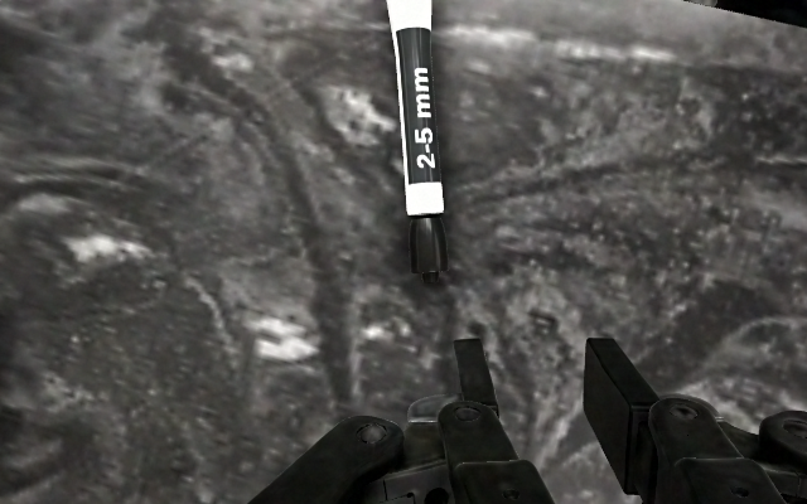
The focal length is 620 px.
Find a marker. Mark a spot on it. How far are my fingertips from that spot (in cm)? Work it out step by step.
Where the fingertips would meet: at (531, 370), depth ≈ 16.5 cm
Marker: at (419, 72), depth ≈ 25.1 cm
Forward = object depth - fingertip depth = 25.1 - 16.5 = 8.6 cm
Right of the fingertips ≈ -2.8 cm
Down from the fingertips ≈ -10.4 cm
Total distance = √(forward² + right² + down²) = √(8.6² + (-2.8)² + (-10.4)²) = 13.8 cm
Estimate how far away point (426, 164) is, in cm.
25.1
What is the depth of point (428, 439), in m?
0.122
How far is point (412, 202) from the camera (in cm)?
25.3
